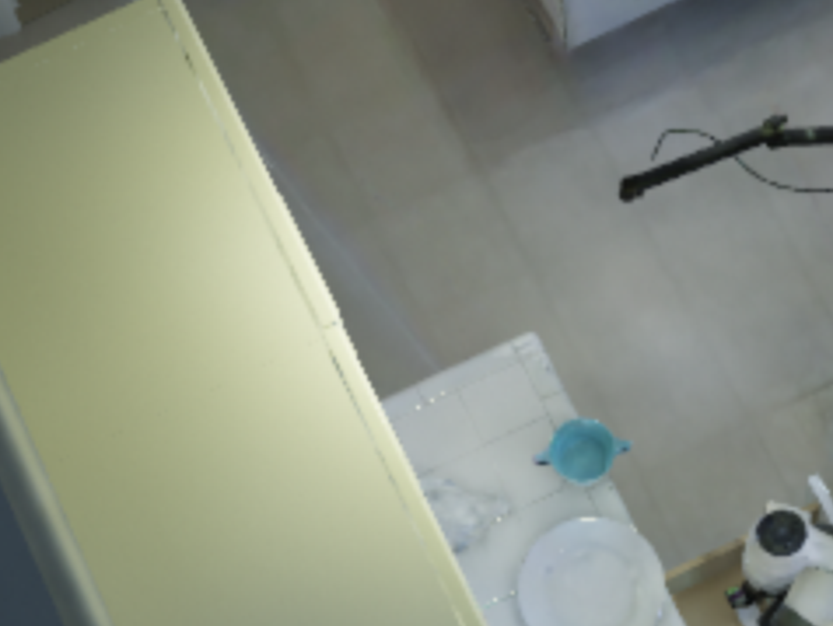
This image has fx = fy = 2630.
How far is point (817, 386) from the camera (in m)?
4.84
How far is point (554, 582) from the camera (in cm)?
379.9
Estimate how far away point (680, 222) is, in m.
4.95
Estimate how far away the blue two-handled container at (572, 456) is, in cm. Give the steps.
Physical size ≈ 10.1 cm
Opposite edges: (553, 434), (610, 468)
Size in pixels = sqrt((610 - 553)^2 + (468 - 434)^2) = 66 px
Depth = focal length * physical size / size in pixels = 2630 * 10.1 / 66 = 402.5 cm
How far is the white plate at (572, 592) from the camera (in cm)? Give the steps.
Physical size ≈ 20.9 cm
Opposite edges: (518, 589), (664, 589)
Size in pixels = 664 - 518 = 146 px
Depth = focal length * physical size / size in pixels = 2630 * 20.9 / 146 = 376.5 cm
